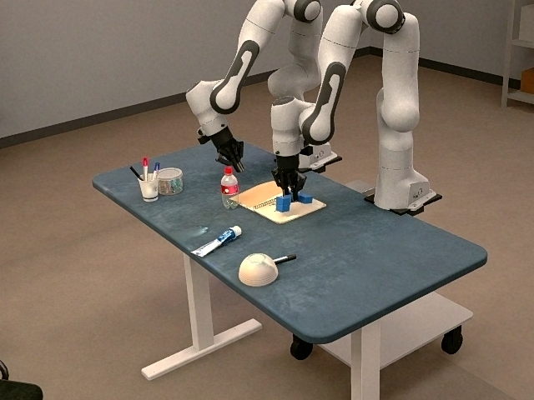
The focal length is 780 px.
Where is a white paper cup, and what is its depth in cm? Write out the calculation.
Position in the image: (150, 185)
Opposite edges: (148, 173), (148, 201)
Span in the image = 201 − 173 = 28 px
True span ≈ 10.3 cm
Depth = focal length × true span / span in the image = 780 × 10.3 / 28 = 286.9 cm
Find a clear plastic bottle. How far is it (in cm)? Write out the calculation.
Position in the image: (229, 192)
Opposite edges: (229, 173), (229, 207)
Span in the image = 207 − 173 = 34 px
True span ≈ 11.9 cm
Depth = focal length × true span / span in the image = 780 × 11.9 / 34 = 273.0 cm
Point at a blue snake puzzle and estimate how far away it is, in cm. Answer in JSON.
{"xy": [284, 205], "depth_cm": 255.6}
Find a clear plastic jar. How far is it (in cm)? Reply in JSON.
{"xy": [170, 185], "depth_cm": 279.2}
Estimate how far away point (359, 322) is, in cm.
202.3
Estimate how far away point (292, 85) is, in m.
2.798
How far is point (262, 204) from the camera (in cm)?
268.2
